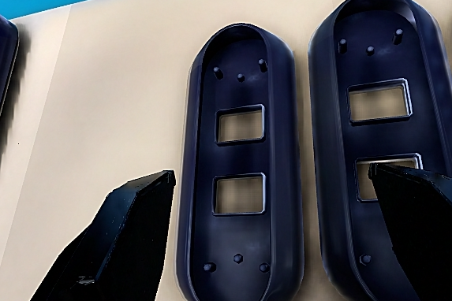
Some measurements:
Would moving the gripper 10 millimetres in its pointing direction leave it still before point (447,132)?
Yep
Would moving the gripper 82 millimetres in its pointing direction leave it still before point (20,209)?
Nope
Give the horizontal offset in the image from the fingertips to point (447,132). In millimeters, please. Number only. Count right as positive.
71
